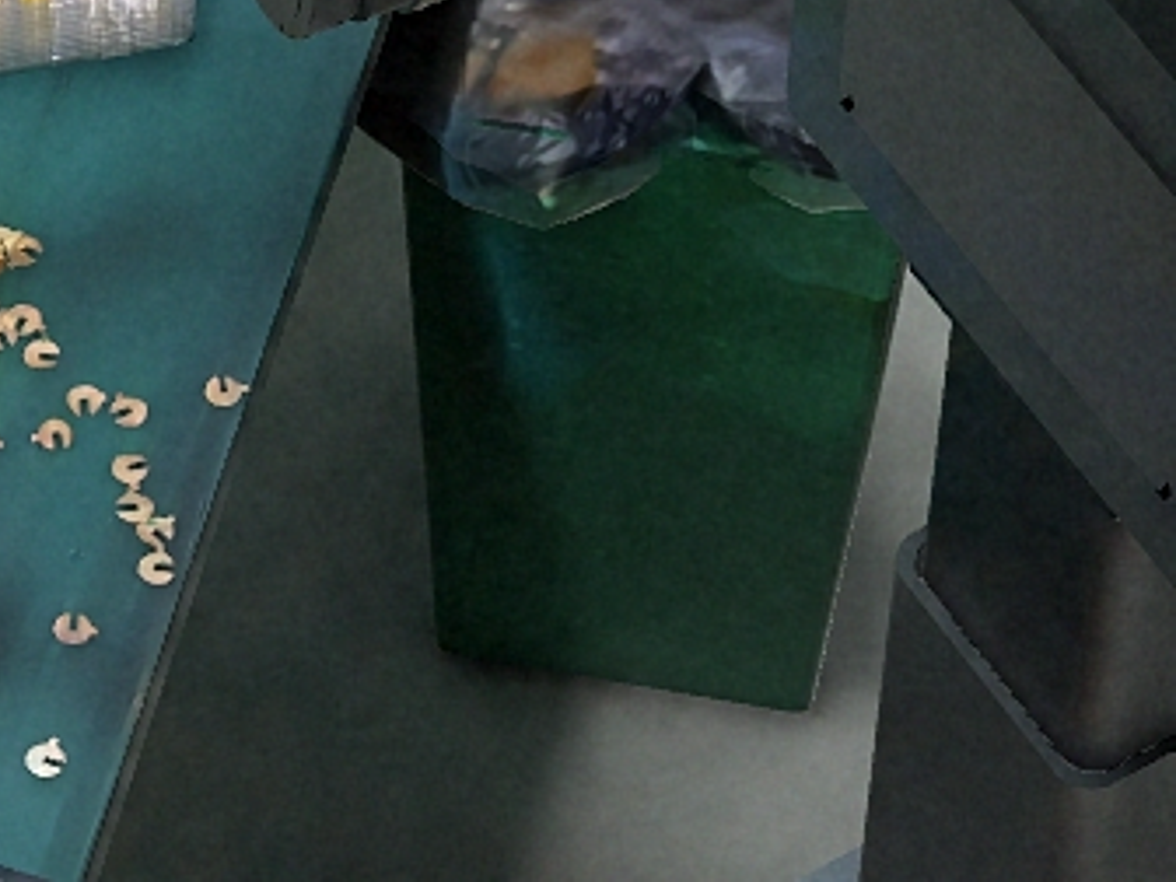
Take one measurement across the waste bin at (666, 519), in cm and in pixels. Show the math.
Real size ≈ 25.6 cm
Opposite edges: (417, 373), (867, 451)
Size in pixels = sqrt((867 - 417)^2 + (451 - 373)^2) = 457 px
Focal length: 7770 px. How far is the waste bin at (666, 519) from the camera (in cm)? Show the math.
Depth = focal length * real size / size in pixels = 7770 * 25.6 / 457 = 435.3 cm
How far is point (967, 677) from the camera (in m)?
3.376
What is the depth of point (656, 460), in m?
4.396
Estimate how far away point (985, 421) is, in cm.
325.9
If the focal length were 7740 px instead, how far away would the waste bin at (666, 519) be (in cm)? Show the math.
Depth = focal length * real size / size in pixels = 7740 * 25.6 / 457 = 433.6 cm
